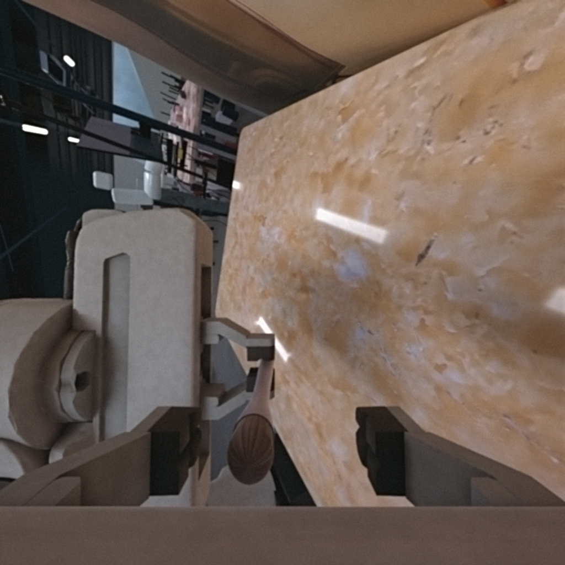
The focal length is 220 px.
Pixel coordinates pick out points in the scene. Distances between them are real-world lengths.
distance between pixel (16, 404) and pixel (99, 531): 5.1 in
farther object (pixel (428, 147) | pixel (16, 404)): pixel (428, 147)
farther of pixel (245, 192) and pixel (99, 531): pixel (245, 192)
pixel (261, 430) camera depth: 2.7 in
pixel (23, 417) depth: 4.2 in
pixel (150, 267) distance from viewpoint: 5.2 in
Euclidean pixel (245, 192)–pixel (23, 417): 26.8 in
